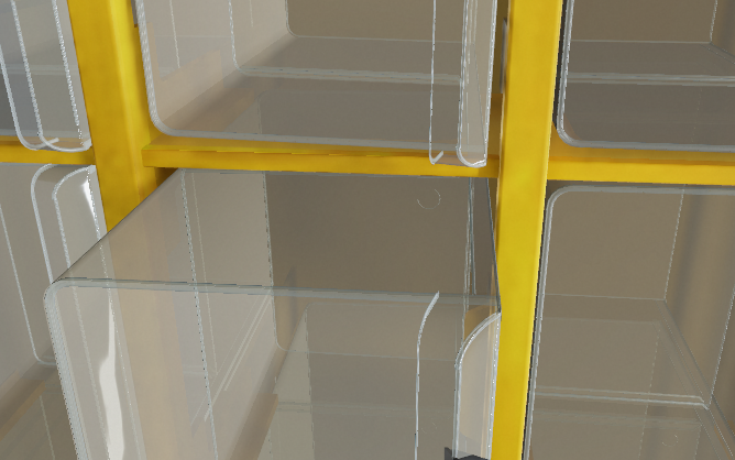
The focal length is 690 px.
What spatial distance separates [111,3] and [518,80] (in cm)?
8.9

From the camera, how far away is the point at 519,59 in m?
0.14

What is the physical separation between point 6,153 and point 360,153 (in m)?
0.09

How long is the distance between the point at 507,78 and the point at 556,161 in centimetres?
2.3

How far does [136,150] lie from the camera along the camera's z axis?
0.539ft

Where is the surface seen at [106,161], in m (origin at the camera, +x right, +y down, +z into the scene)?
(-0.062, -0.016, 0.165)

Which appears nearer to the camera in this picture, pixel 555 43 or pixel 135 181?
pixel 555 43

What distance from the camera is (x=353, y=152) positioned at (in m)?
0.16

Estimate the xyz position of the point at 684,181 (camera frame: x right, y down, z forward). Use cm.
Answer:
(7.2, -1.1, 15.3)

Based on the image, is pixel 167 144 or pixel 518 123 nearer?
pixel 518 123

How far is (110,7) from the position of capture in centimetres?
14.9

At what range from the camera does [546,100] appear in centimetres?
14.6

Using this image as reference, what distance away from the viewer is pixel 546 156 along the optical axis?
0.497ft

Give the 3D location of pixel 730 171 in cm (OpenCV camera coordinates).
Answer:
(8.1, -1.3, 15.1)

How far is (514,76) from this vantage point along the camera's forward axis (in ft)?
0.47

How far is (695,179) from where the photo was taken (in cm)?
15.2

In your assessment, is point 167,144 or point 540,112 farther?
point 167,144

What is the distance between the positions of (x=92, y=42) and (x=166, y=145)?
29mm

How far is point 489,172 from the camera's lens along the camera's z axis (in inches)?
6.21

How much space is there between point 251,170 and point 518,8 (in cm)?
7.1

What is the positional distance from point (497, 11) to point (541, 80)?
0.491ft
